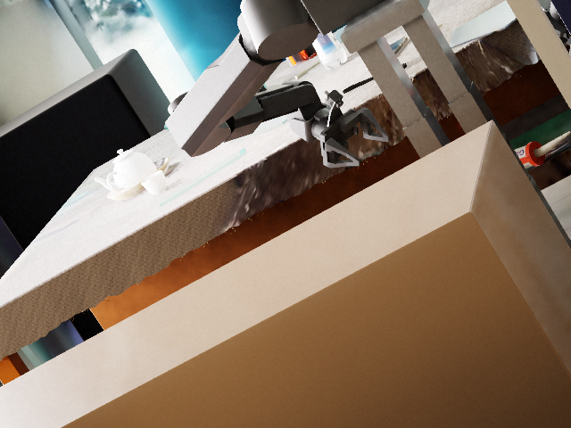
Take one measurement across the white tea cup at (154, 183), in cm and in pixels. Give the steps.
Actual size ≈ 5.3 cm
Endpoints: (146, 189), (165, 177)
Size in the image = sqrt((165 - 146)^2 + (189 - 177)^2) = 22 px
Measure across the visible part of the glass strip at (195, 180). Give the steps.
Actual size ≈ 23.5 cm
Endpoints: (159, 203), (245, 150)
Size in the image = sqrt((245 - 159)^2 + (203 - 150)^2) = 101 px
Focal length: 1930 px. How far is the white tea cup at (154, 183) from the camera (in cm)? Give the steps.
Distance from the camera = focal length * actual size / size in the image = 1930 * 5.3 / 22 = 465.0 cm
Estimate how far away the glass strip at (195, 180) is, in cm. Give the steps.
Distance from the camera = focal length * actual size / size in the image = 1930 * 23.5 / 101 = 449.1 cm
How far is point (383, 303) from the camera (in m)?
2.598
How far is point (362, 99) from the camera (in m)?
4.247
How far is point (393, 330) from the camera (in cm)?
260.8
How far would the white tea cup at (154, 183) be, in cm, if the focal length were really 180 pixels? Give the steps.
Distance from the camera = focal length * actual size / size in the image = 180 * 5.3 / 22 = 43.4 cm
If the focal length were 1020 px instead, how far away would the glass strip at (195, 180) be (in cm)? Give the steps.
Distance from the camera = focal length * actual size / size in the image = 1020 * 23.5 / 101 = 237.3 cm
